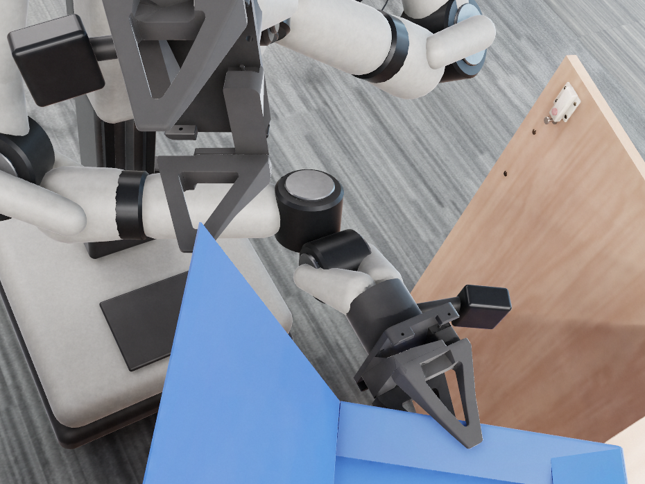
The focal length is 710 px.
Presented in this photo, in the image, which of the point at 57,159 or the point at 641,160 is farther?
the point at 641,160

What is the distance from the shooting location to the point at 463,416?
1315mm

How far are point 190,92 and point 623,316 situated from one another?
0.74 m

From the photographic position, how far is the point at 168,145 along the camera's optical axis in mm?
1809

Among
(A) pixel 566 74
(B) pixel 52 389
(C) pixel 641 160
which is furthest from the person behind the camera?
(B) pixel 52 389

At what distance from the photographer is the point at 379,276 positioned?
0.60 meters

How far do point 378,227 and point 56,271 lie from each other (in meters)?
0.80

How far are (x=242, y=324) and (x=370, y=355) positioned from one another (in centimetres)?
21.1

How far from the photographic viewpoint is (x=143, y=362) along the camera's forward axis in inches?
50.15

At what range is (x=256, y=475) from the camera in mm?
380

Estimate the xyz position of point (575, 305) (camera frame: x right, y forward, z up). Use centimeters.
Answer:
(34.9, 98.0, -8.7)

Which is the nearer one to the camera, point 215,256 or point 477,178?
point 215,256

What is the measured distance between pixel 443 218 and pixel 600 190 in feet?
3.19

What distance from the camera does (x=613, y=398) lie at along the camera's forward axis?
0.93 meters

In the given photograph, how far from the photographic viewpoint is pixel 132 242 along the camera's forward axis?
4.548 ft

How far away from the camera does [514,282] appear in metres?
1.11

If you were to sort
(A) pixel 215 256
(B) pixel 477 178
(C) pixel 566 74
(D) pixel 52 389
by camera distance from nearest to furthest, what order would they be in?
1. (A) pixel 215 256
2. (C) pixel 566 74
3. (D) pixel 52 389
4. (B) pixel 477 178

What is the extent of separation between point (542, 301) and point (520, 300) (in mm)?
54

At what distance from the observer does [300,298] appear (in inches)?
64.95

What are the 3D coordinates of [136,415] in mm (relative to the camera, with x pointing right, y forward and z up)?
(-347, 1331, -324)

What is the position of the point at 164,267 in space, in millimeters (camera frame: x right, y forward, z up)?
(-310, 1394, -50)

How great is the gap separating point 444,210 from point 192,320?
63.49 inches

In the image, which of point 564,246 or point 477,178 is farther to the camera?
point 477,178
